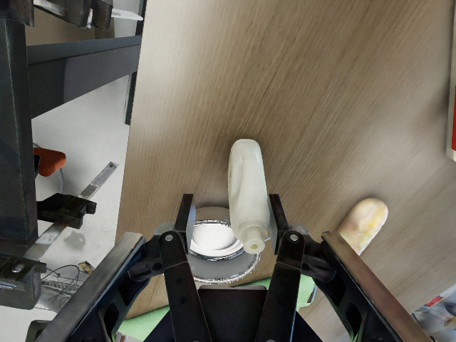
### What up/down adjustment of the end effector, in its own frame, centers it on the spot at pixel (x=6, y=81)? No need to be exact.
0.08 metres up

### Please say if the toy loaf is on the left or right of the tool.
right

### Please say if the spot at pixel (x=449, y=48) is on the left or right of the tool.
right

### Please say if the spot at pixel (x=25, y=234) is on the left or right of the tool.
left

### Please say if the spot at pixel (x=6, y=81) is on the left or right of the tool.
left

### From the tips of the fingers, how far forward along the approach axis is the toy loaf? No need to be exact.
about 0.03 metres

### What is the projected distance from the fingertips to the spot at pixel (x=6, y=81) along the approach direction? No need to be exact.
about 0.05 metres

